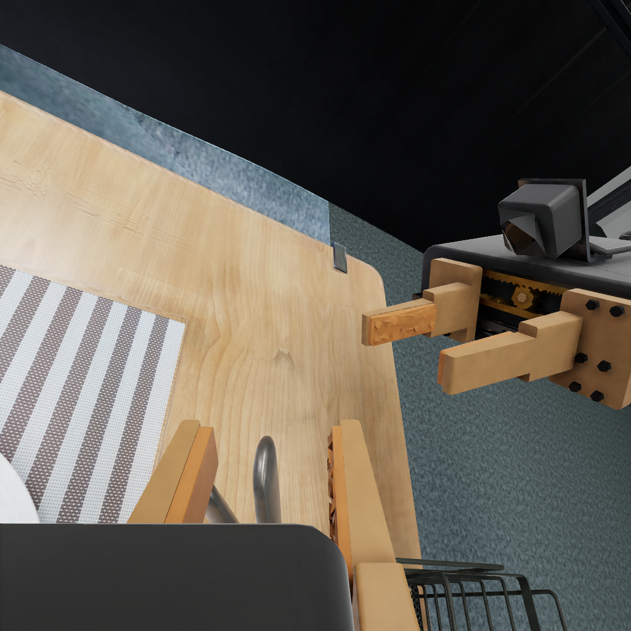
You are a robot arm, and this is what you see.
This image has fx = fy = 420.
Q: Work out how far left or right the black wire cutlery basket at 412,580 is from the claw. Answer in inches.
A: 2.9 inches to the right.
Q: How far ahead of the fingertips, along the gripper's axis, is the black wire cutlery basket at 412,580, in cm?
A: 9.3 centimeters.
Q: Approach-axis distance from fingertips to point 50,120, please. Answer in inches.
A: 14.3 inches.
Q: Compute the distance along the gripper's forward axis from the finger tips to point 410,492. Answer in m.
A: 0.218 meters.
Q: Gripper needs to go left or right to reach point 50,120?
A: Left.
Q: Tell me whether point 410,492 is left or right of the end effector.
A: Right.
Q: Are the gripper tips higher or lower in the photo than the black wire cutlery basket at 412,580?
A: Higher.
